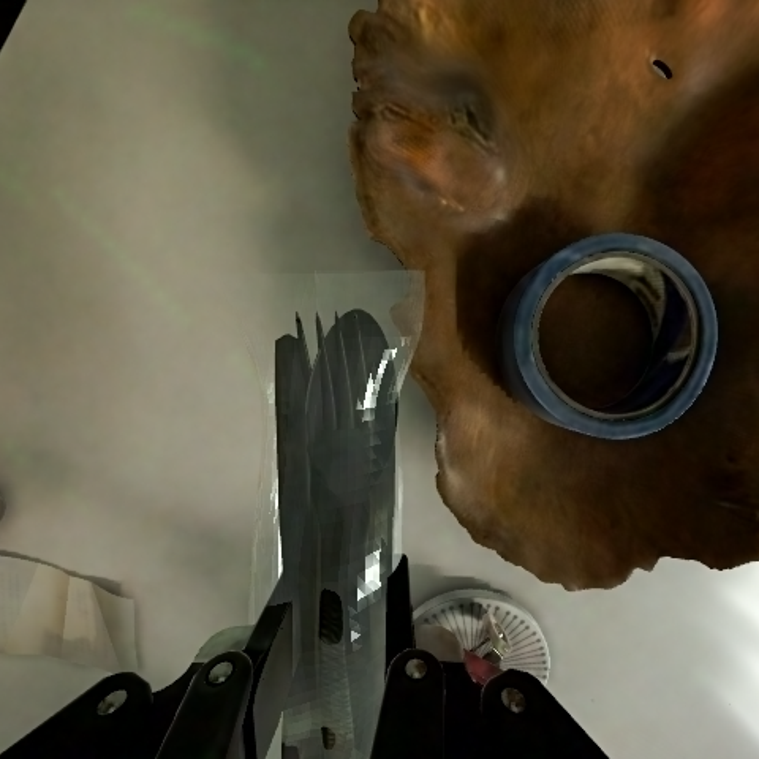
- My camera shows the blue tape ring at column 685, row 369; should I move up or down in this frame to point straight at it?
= up
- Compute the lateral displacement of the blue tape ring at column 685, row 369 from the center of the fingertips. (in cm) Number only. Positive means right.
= 15
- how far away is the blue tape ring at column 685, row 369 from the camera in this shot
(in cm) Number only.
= 16
